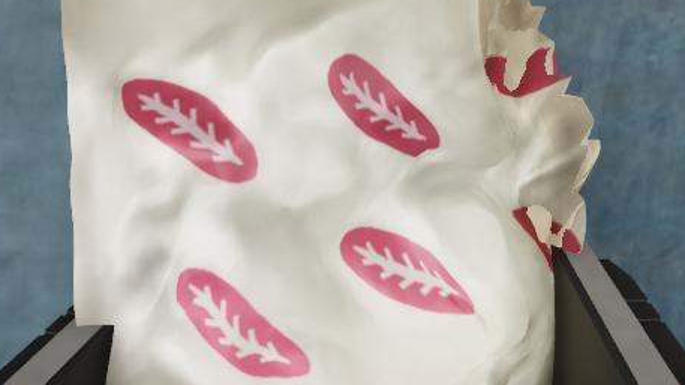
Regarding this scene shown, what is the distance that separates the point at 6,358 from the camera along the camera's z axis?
162mm

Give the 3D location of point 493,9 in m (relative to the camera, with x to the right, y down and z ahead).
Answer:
(0.030, -0.036, 0.084)

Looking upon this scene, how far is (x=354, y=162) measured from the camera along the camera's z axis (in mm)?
73

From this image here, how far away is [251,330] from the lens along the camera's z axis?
0.07 meters

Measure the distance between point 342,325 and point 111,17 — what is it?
0.06 meters

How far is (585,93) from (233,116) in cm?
14.9

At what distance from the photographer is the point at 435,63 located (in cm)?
7.7

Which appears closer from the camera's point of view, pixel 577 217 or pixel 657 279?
pixel 577 217

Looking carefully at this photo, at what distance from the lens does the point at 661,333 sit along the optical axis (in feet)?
0.19

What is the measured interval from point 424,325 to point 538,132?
0.128ft

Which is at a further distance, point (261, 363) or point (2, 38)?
point (2, 38)

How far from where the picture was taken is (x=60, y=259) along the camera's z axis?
0.535 ft

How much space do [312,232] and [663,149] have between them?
0.16 metres

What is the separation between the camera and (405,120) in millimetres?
76

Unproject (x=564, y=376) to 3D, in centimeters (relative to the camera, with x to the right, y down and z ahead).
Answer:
(3.7, 3.0, 6.7)

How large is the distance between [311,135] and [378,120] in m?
0.01

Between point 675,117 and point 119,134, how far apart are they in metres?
0.19

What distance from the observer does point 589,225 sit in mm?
160

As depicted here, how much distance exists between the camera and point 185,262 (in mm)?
66

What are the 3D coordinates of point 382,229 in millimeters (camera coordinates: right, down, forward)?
(7, 6, 72)

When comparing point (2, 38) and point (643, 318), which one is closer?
point (643, 318)
